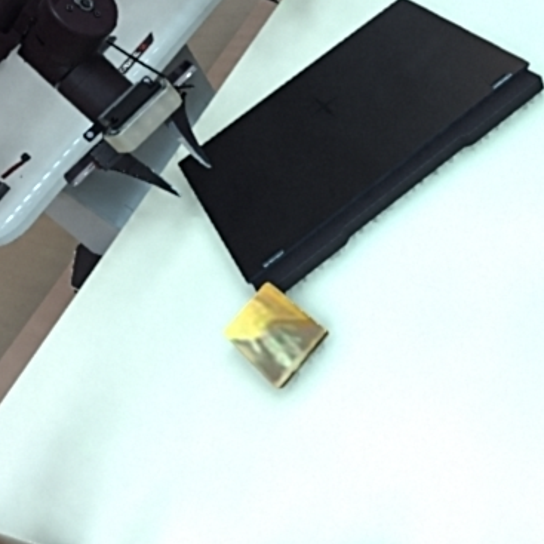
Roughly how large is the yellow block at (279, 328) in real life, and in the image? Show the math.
Physical size ≈ 6.2 cm
Opposite edges: (250, 363), (298, 307)
Size in pixels = √((298 - 250)² + (363 - 307)²) = 74 px
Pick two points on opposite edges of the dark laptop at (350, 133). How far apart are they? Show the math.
Physical size ≈ 35.5 cm
Opposite edges: (219, 236), (477, 34)
Size in pixels = √((477 - 219)² + (236 - 34)²) = 328 px
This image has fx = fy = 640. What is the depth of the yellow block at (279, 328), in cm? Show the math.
Depth = focal length × physical size / size in pixels = 640 × 6.2 / 74 = 53.6 cm
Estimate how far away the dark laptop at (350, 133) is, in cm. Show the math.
Depth = focal length × physical size / size in pixels = 640 × 35.5 / 328 = 69.3 cm
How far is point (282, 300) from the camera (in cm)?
57.3
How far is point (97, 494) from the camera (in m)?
0.566
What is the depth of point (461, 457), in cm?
46.3
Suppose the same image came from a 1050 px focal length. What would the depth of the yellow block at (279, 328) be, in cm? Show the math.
Depth = focal length × physical size / size in pixels = 1050 × 6.2 / 74 = 88.0 cm
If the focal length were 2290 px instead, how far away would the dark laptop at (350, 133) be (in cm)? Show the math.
Depth = focal length × physical size / size in pixels = 2290 × 35.5 / 328 = 247.9 cm
